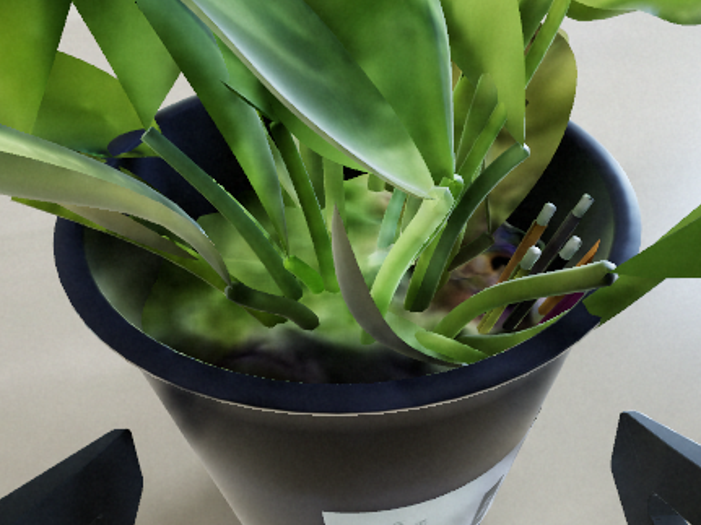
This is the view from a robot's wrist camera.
Give the depth of pixel (78, 347) relative to the camera. Measure in inches. Return JSON.
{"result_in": 8}

what depth is pixel (519, 384) at
Measure in inches. Return JSON.
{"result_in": 3}

Identify whichever of pixel (493, 369) and pixel (584, 423) lies farther from the camera. Return JSON.
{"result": "pixel (584, 423)"}

Please identify which of pixel (91, 340) and pixel (534, 340) is nearest the camera. Return JSON.
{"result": "pixel (534, 340)"}

What is the distance between the camera and pixel (696, 69), in inches? Return JSON.
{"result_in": 15}

